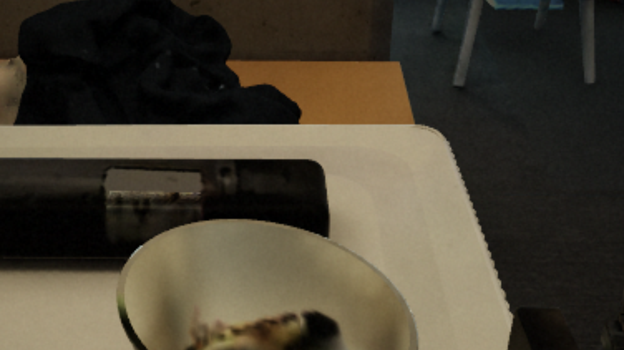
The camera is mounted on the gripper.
[request] Check the photo: how much farther is point (135, 97) than point (306, 297)? [centimetres]
[reply] 37.4cm
[request] Please report the distance between the lens and point (355, 183). [centimetres]
[reply] 39.1cm
[request] I'm trying to tell which is farther from the camera, point (251, 320) or point (566, 334).
[reply] point (251, 320)
[request] In this picture, how far from the camera is point (87, 130)? [centimetres]
[reply] 42.1cm
[request] Roughly how far is point (87, 130) from point (355, 183) in the actual scene? [centimetres]
[reply] 13.9cm
[request] From the camera, how far is point (161, 155)? [centimetres]
[reply] 40.6cm
[request] How far apart are point (251, 320) and point (135, 97) in real space, point to point? [centimetres]
[reply] 39.7cm
